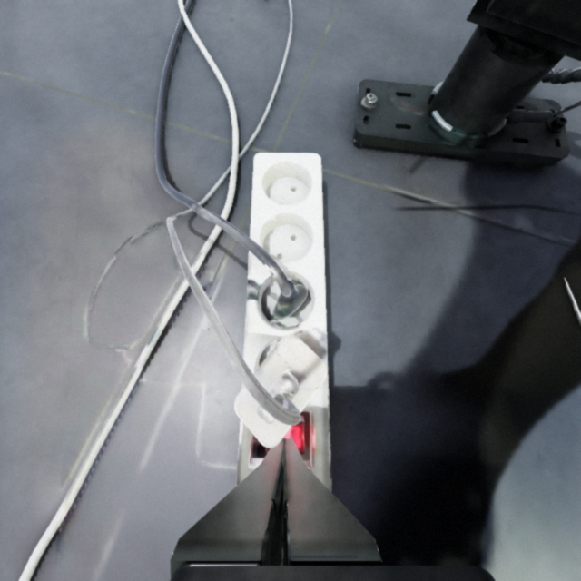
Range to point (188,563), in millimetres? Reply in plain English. The distance from the camera to point (188,563) comes out to 49 millimeters.
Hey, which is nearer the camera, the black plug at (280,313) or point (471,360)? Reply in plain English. Between the black plug at (280,313) and point (471,360), the one that comes first in depth is the black plug at (280,313).
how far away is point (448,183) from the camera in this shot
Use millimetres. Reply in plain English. The range from the camera to point (448,183) is 215 millimeters.
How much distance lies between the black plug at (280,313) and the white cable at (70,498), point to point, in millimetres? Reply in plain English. distance from the black plug at (280,313) to the white cable at (70,498) is roughly 191 millimeters
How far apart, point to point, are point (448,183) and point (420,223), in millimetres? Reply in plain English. Point (420,223) lies at a distance from point (448,183) of about 54 millimeters.
